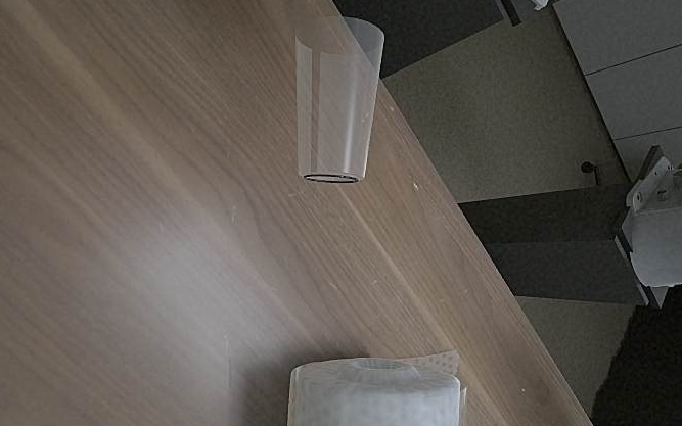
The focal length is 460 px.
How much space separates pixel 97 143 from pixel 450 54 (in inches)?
70.22

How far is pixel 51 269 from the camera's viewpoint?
0.874 ft

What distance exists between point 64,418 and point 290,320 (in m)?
0.16

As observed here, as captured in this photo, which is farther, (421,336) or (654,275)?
(654,275)

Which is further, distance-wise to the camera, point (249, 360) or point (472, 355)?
point (472, 355)

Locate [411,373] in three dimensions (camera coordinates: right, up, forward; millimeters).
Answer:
(48, -111, 316)

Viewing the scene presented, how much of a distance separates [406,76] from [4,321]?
1.62m

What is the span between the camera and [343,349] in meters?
0.39

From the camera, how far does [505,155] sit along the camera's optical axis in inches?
79.98

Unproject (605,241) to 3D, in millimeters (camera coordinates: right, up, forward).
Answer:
(391, -43, 698)

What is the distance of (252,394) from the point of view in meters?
0.33

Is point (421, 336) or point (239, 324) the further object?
point (421, 336)

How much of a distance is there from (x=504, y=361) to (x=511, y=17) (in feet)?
1.33

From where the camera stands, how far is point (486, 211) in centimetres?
95.1

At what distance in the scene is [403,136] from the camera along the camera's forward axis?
0.45 m

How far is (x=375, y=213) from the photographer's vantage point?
420 mm

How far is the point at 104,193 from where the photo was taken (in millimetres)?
287
